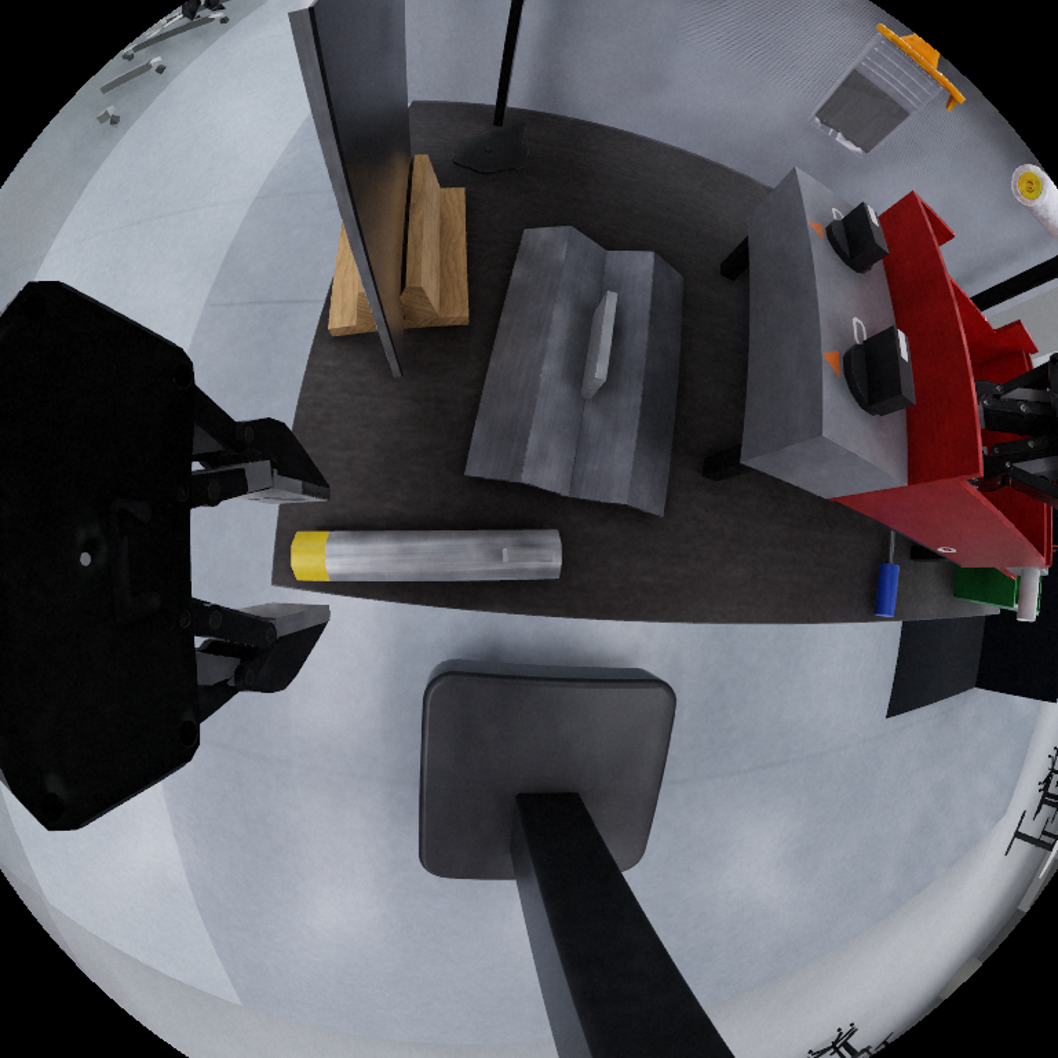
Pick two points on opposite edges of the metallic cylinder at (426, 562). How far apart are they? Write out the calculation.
True size ≈ 2.4 cm
Opposite edges: (426, 530), (426, 581)
Size in pixels = 581 - 530 = 51 px
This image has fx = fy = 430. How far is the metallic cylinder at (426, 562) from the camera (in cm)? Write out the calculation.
Distance = focal length × true size / size in pixels = 430 × 2.4 / 51 = 20.2 cm
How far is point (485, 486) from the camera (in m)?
0.23
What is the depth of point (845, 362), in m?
0.14
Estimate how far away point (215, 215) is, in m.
0.98
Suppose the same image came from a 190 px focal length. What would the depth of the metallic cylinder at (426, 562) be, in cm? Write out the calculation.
Distance = focal length × true size / size in pixels = 190 × 2.4 / 51 = 8.9 cm
